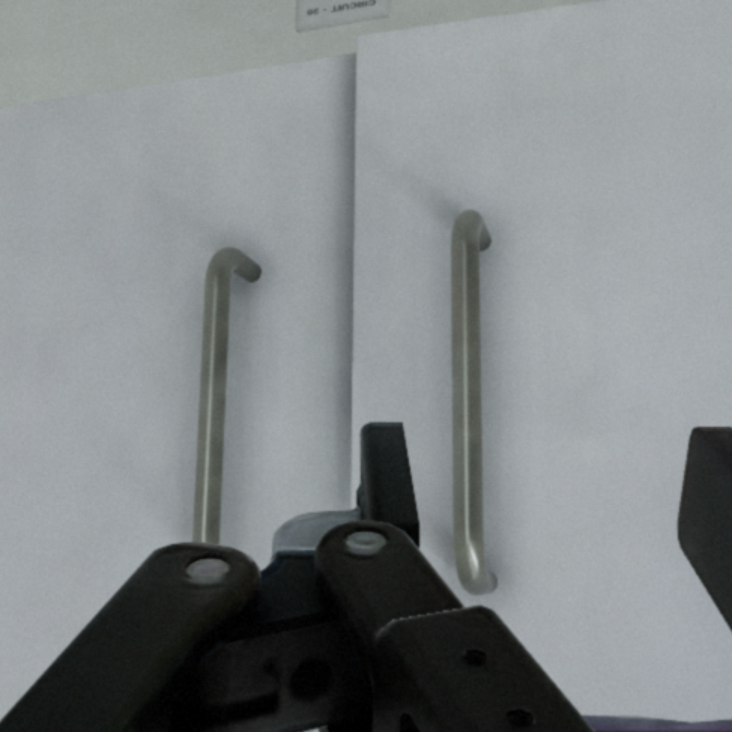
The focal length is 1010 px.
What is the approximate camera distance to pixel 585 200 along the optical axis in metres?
0.302

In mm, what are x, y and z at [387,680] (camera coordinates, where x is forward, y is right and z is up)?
(99, 2, -31)

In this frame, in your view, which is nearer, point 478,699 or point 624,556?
point 478,699

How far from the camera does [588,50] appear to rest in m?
0.312

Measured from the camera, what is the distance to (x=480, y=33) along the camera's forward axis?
32.3cm

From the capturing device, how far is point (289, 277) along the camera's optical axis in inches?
13.24

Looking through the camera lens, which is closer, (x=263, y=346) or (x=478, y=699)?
(x=478, y=699)

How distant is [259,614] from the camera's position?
0.116 m

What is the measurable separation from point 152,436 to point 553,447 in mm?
135

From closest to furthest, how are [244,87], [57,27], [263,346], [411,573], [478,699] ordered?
[478,699] → [411,573] → [263,346] → [244,87] → [57,27]

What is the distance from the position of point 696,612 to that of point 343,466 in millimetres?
111

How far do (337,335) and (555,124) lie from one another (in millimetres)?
95

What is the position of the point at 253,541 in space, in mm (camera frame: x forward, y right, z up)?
(321, -36, -56)

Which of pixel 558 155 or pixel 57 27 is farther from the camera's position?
pixel 57 27

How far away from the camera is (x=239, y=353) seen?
0.336m

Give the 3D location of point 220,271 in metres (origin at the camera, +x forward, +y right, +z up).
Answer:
(0.312, -0.045, 0.029)

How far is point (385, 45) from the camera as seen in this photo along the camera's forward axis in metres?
0.332

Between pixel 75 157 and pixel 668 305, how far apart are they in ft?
0.722

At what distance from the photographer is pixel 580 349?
0.293 meters

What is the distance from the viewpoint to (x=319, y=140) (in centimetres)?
34.4

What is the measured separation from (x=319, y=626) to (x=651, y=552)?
0.598ft

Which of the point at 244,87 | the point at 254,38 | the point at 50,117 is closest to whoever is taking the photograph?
the point at 244,87

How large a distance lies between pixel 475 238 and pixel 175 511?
135 mm
